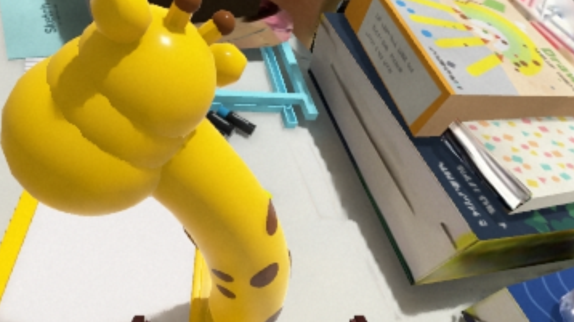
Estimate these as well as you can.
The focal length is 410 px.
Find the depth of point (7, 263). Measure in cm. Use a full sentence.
Point (7, 263) has a depth from the camera of 23 centimetres.
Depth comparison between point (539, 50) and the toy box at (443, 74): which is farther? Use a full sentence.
Comparing point (539, 50) with the toy box at (443, 74), the object at greater depth is point (539, 50).
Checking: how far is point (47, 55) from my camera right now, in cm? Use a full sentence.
Point (47, 55) appears at a camera distance of 44 centimetres.
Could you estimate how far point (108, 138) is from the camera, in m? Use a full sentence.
The distance from the camera to point (108, 138) is 0.11 metres.
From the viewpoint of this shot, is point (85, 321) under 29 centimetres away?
yes
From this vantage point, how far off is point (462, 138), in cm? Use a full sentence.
In camera coordinates, point (462, 138) has a depth of 39 centimetres.
